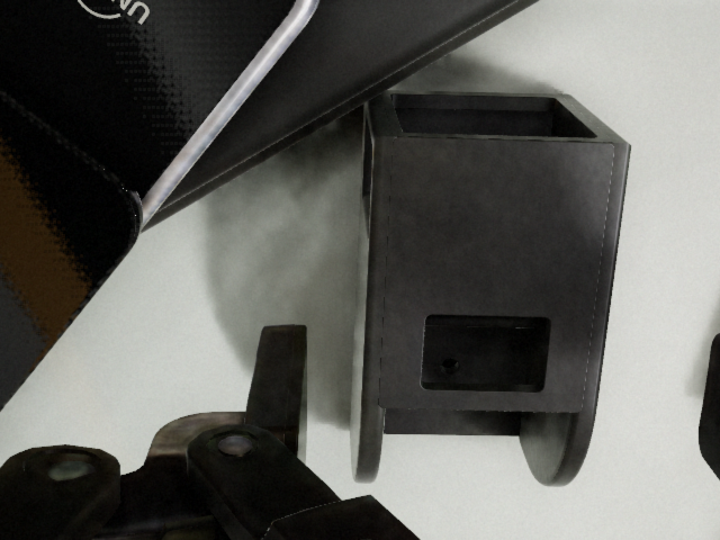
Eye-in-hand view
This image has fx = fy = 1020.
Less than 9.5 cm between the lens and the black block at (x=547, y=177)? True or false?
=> false
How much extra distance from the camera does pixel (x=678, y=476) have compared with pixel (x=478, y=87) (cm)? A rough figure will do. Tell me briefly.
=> 3 cm.
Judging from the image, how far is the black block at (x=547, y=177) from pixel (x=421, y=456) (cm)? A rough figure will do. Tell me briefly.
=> roughly 9 cm
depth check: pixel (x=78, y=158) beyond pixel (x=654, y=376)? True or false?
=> false
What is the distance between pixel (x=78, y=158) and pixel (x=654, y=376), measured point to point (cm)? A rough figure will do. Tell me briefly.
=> About 14 cm.
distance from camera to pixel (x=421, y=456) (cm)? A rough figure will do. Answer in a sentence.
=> The depth is 25 cm.
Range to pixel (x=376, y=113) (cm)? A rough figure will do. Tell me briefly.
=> 19 cm or so.
